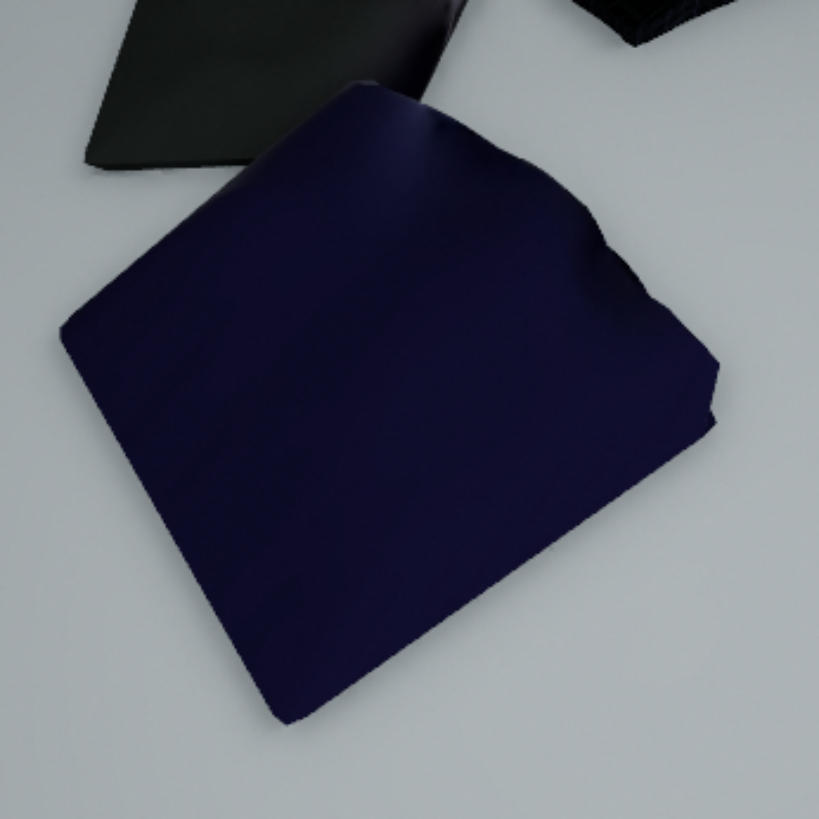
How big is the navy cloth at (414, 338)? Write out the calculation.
Physical size ~ 17.3 cm
Edges: (161, 518), (591, 214)
Apparent size = sqrt((591 - 161)**2 + (518 - 214)**2) = 527 px
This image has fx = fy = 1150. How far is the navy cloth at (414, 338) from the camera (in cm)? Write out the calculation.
Distance = focal length * physical size / apparent size = 1150 * 17.3 / 527 = 37.8 cm
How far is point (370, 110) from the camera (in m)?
0.41
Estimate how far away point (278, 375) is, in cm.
37.1
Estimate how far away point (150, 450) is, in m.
0.38
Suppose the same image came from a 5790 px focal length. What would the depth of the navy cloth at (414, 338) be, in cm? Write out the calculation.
Distance = focal length * physical size / apparent size = 5790 * 17.3 / 527 = 190.1 cm
